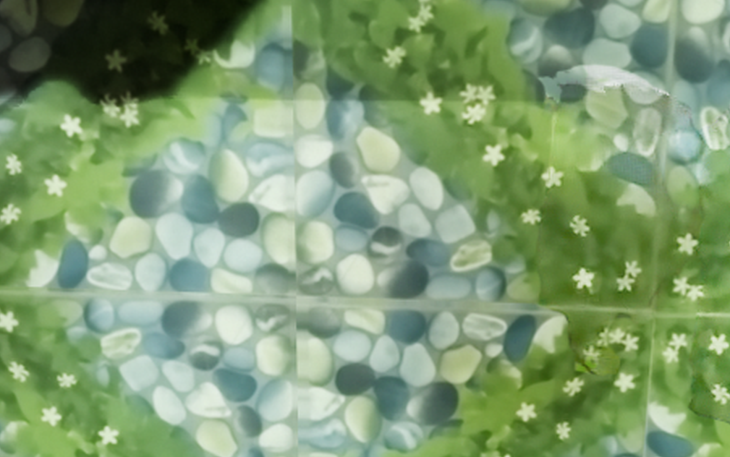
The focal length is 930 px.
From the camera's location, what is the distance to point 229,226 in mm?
1061

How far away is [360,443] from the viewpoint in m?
1.07

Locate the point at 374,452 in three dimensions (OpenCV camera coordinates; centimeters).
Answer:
(1.2, 26.2, 107.5)

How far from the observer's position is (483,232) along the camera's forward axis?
102.2 centimetres

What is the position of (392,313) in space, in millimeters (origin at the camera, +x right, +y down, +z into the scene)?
(33, 97, 1049)

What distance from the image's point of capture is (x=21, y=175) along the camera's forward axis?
108.4 cm

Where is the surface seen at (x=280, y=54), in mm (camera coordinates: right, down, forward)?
(-84, -181, 1027)

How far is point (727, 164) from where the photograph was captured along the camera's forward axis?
0.97m

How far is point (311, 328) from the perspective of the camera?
1064mm

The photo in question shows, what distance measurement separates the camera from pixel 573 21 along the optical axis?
3.211 ft

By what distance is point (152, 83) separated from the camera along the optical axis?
3.446ft

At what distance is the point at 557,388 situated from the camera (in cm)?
103.4
